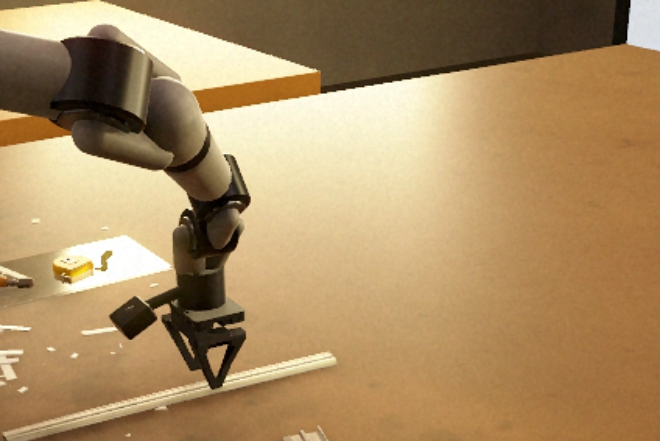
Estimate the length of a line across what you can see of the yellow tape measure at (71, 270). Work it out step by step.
Real size ≈ 5.9 cm
Edges: (53, 270), (93, 270)
Size in the image = 93 - 53 = 40 px
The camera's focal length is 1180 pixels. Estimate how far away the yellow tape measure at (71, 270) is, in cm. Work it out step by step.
Depth = focal length × real size / size in the image = 1180 × 5.9 / 40 = 174.1 cm
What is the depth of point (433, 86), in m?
2.91
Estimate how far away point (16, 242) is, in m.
1.93
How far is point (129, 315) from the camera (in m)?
1.33
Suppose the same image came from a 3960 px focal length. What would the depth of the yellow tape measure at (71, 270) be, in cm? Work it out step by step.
Depth = focal length × real size / size in the image = 3960 × 5.9 / 40 = 584.1 cm
